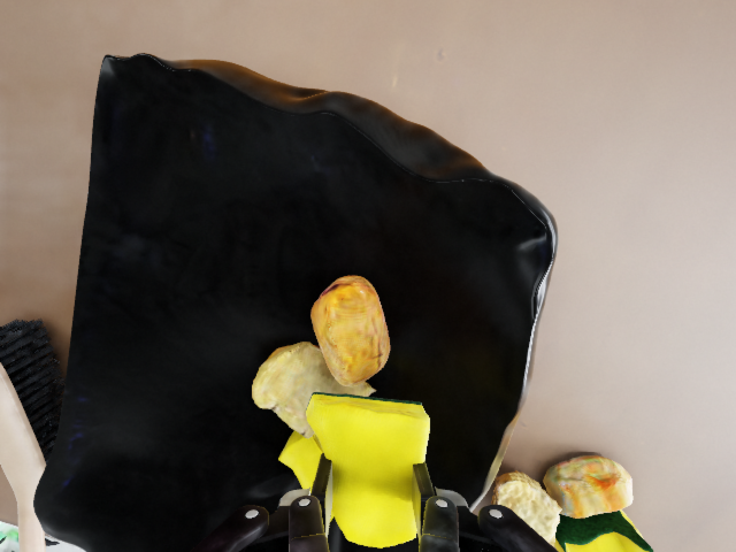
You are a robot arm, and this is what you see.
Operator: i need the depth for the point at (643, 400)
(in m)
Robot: 0.297 meters.
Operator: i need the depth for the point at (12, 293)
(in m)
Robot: 0.305 meters.
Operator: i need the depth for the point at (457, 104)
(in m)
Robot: 0.243 meters.
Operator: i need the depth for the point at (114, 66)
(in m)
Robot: 0.157 meters.
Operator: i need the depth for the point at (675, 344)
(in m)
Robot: 0.282 meters.
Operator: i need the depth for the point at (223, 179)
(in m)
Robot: 0.183 meters.
